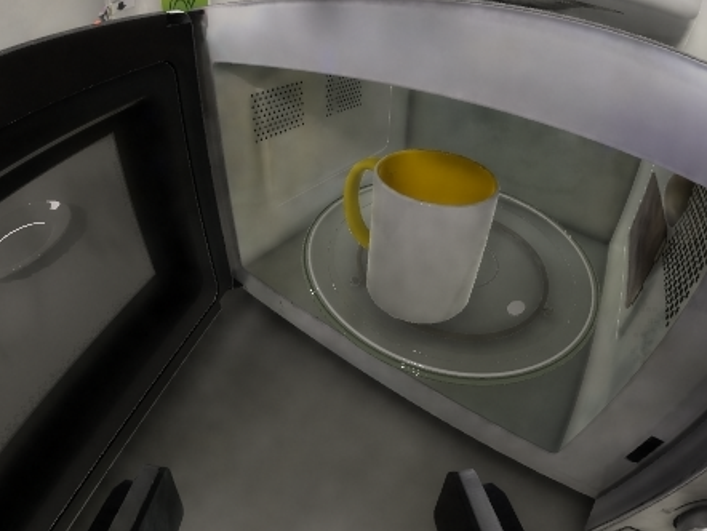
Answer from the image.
### side-to-side offset of the glass turntable plate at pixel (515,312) from fingertips
No need to be exact.
right 15 cm

### how far to strafe and how far to raise or lower to aim at the white mug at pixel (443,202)
No need to be exact.
right 10 cm, up 5 cm

### Give me the range from the camera to the white mug. No need to be exact.
around 27 cm

### Side offset from my fingertips to the spot at pixel (375,216)? No need to be exact.
right 4 cm

### Which way to the spot at pixel (586,163) from the tool tip, left or right?
right

### In the gripper frame, how far must I translate up or down so I'm aligned with the spot at pixel (586,163)? No need to be exact.
up 9 cm

### Please state the horizontal and vertical adjustment that aligns the gripper's axis with the spot at pixel (682,307). No need to be exact.
right 14 cm, up 3 cm

